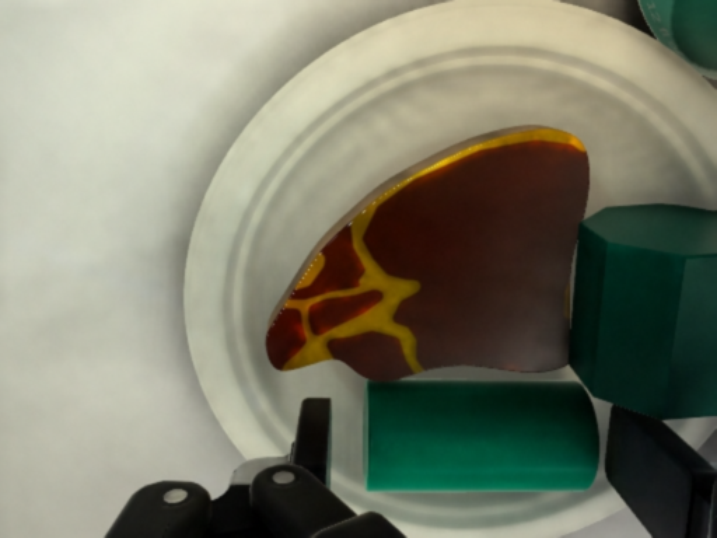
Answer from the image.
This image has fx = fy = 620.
Shift the hand to face the point at (x=329, y=195): how much over and up or down, in cm? Number only. Count right and up as positive.

[-3.6, +6.0]

Is the point at (x=34, y=533) left or right of the gripper, and by how much, in cm? Number only. Count right as positive.

-13.2

Should the TCP slide left or right to align with the point at (x=333, y=209)?

left

In camera terms, does the TCP go up or down to point at the point at (x=34, y=533)?

down

How far away does the point at (x=329, y=195) sit from the point where this was shot, in cm? Number only.

16.3

